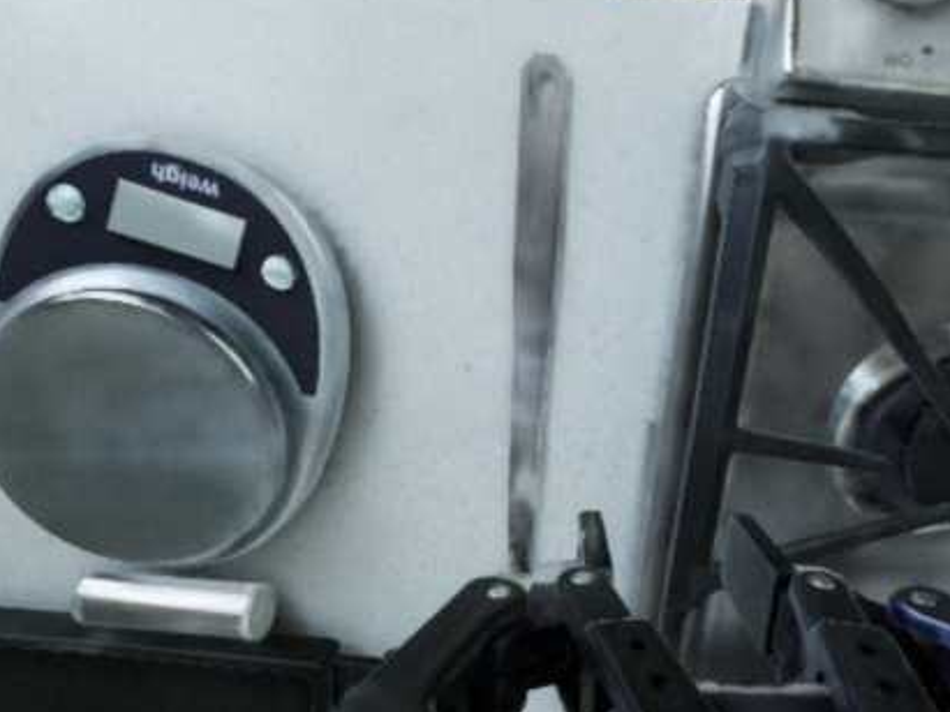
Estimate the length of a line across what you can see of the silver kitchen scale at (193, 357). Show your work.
Actual size ≈ 19.2 cm
Edge pixels: (127, 561), (197, 141)
Size in pixels = sqrt((197 - 127)^2 + (561 - 141)^2) = 426 px
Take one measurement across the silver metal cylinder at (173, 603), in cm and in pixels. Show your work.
Actual size ≈ 2.7 cm
Edge pixels: (171, 632), (175, 578)
Size in pixels = sqrt((175 - 171)^2 + (632 - 578)^2) = 54 px
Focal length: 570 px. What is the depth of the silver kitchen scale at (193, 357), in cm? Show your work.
Depth = focal length * actual size / size in pixels = 570 * 19.2 / 426 = 25.7 cm
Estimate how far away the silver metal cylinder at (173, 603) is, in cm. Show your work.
Depth = focal length * actual size / size in pixels = 570 * 2.7 / 54 = 28.5 cm
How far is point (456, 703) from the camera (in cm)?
9.6
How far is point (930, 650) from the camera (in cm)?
11.2
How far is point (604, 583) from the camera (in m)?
0.12
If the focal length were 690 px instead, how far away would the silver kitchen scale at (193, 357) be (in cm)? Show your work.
Depth = focal length * actual size / size in pixels = 690 * 19.2 / 426 = 31.1 cm
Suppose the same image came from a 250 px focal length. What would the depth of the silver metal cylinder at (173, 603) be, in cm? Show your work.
Depth = focal length * actual size / size in pixels = 250 * 2.7 / 54 = 12.5 cm
